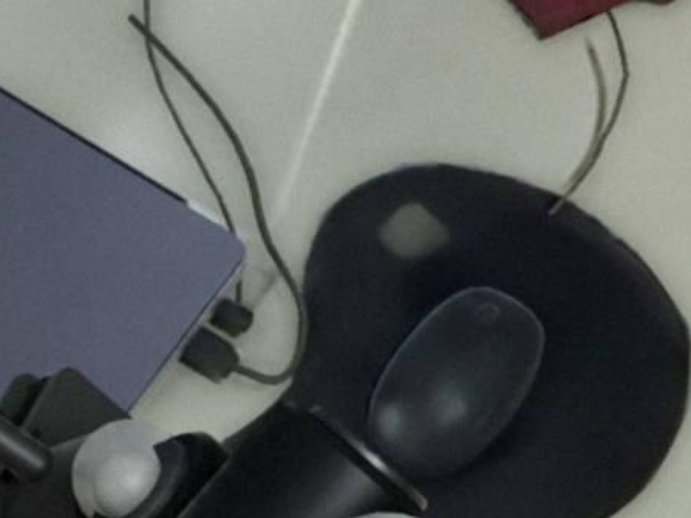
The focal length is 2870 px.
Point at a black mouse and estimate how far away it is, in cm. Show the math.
Location: (430, 432)
Opposite edges: (402, 462), (511, 298)
Size in pixels = sqrt((511 - 402)^2 + (462 - 298)^2) = 197 px
Real size: about 8.8 cm
Depth = focal length * real size / size in pixels = 2870 * 8.8 / 197 = 128.2 cm
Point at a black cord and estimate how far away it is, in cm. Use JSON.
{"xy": [252, 184], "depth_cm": 128.5}
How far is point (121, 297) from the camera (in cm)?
123.8
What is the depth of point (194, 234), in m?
1.25
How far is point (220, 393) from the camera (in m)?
1.25
